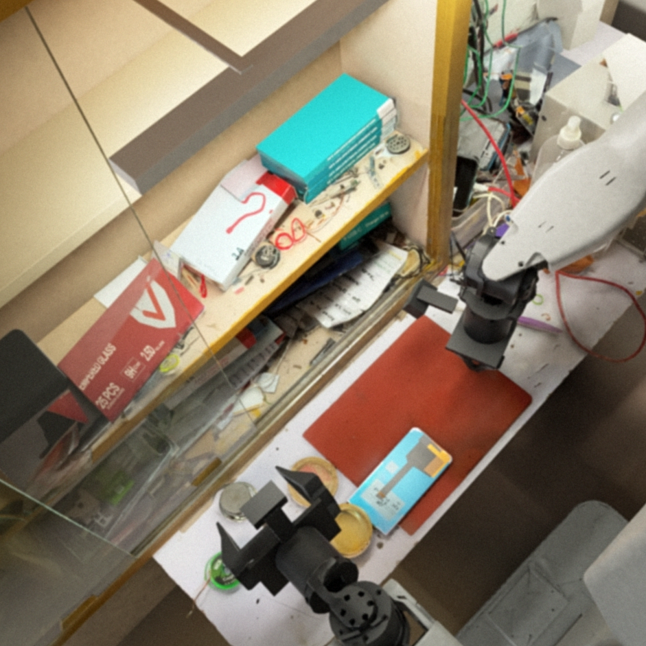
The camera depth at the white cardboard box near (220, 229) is 33 in.
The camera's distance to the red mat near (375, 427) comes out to 39 in.
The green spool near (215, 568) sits 36 in from the camera.
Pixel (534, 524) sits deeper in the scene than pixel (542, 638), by 13 in.
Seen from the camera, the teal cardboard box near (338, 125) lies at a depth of 33 in.
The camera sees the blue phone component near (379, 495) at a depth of 37 in.
